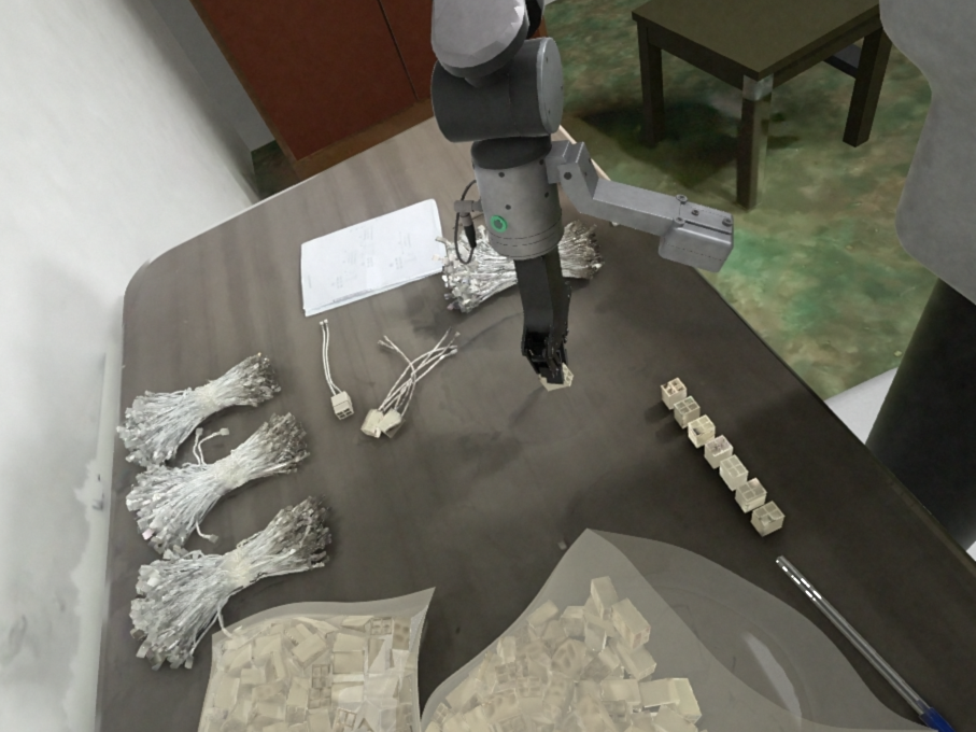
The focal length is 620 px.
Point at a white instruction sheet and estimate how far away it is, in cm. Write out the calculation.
Location: (402, 239)
Edges: (301, 281), (442, 233)
Size in pixels = √((442 − 301)² + (281 − 233)²) = 149 px
True size ≈ 20.9 cm
Distance = focal length × true size ÷ size in pixels = 620 × 20.9 ÷ 149 = 87.0 cm
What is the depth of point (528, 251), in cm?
45.9
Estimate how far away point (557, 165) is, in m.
0.42
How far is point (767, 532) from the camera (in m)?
0.50
